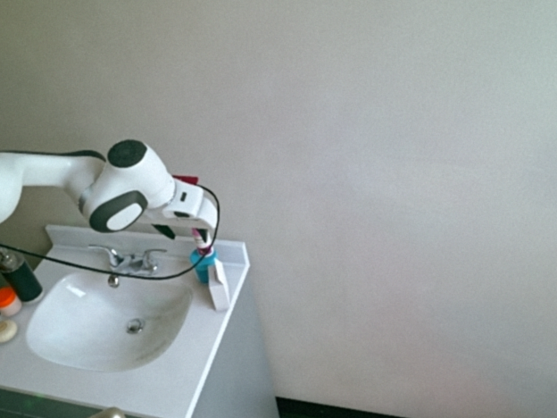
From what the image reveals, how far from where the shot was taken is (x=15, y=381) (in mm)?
1142

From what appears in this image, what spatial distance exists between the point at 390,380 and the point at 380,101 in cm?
96.2

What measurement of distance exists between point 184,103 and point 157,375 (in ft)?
1.97

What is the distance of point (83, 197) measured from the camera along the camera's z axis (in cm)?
92.5

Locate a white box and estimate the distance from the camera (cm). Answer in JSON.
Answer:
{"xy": [222, 302], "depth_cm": 122.1}

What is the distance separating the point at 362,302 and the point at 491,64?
2.304ft

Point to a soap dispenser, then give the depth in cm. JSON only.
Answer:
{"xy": [24, 273], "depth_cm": 127.2}

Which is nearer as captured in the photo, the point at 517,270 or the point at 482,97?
the point at 482,97

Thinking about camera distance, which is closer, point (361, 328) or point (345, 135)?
point (345, 135)

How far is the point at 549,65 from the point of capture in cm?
88.5

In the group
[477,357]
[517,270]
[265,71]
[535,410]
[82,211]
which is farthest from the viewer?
[535,410]

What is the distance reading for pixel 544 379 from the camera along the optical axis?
1.42m

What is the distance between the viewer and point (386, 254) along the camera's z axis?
124.6 cm

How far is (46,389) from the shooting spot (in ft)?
3.66

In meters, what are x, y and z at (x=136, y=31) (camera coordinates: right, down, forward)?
(-0.279, -0.346, 1.014)

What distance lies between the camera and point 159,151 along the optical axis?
3.934 feet

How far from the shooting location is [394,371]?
5.094 ft

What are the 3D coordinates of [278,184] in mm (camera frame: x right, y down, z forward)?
(1, -55, 1182)

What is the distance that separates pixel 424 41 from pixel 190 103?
479 mm
